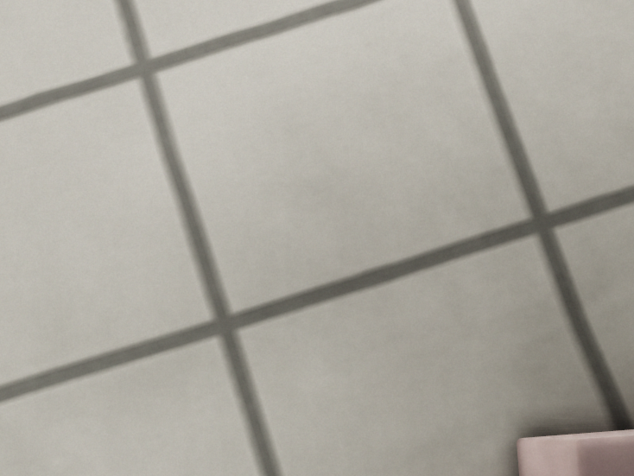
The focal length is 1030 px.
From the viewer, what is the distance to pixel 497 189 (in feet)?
0.486

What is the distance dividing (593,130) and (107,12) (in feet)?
0.241

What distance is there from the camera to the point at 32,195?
0.148 m

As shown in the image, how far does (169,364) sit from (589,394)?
0.058 metres

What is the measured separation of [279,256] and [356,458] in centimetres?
3.0

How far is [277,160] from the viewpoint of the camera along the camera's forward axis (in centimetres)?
14.9

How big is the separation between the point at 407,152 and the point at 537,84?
0.022 m

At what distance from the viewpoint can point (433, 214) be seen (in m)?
0.147

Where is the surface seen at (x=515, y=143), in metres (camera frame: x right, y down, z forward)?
(0.028, -0.014, 0.149)

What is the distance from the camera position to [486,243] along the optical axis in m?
0.147

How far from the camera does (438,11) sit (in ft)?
0.498

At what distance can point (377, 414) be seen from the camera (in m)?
0.142

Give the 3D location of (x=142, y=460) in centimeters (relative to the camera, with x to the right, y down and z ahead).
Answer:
(-2.4, 3.1, 14.1)

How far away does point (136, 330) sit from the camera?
0.145m

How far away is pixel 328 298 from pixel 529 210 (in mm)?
31

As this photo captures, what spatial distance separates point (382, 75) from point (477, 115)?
15 mm

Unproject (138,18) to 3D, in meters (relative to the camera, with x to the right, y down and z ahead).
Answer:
(-0.026, -0.033, 0.153)

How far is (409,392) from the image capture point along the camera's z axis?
14.3 cm
